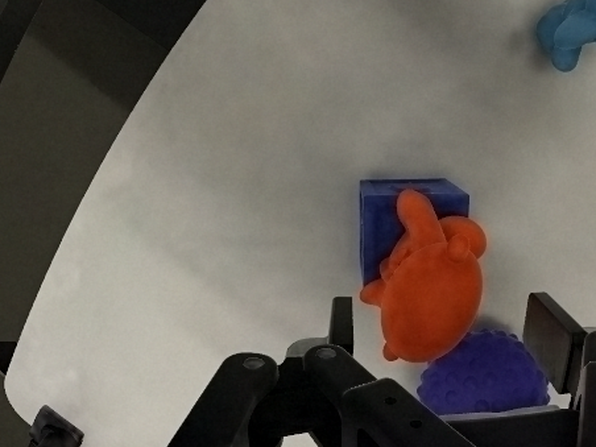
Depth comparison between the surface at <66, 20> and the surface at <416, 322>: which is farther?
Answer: the surface at <66, 20>
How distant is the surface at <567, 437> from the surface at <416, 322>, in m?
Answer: 0.08 m
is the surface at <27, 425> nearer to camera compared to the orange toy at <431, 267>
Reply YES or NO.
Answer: NO
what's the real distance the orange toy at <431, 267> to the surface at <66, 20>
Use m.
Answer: 1.16 m
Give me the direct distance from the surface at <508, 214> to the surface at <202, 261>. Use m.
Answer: 0.20 m
